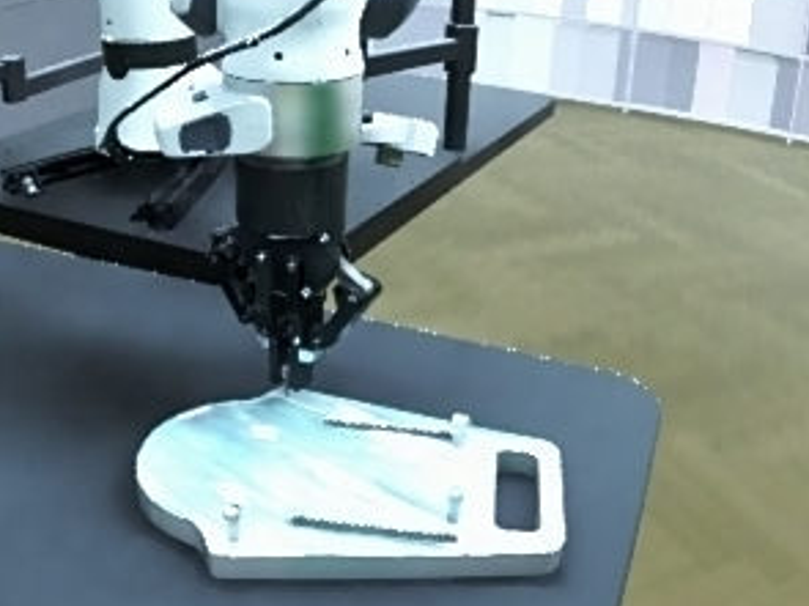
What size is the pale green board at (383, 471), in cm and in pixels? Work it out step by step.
Physical size ~ 28.1 cm
Opposite edges: (134, 471), (559, 471)
Size in pixels = 559 - 134 = 425 px
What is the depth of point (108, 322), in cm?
78.5
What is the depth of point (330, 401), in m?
0.640
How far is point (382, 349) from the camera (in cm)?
75.3
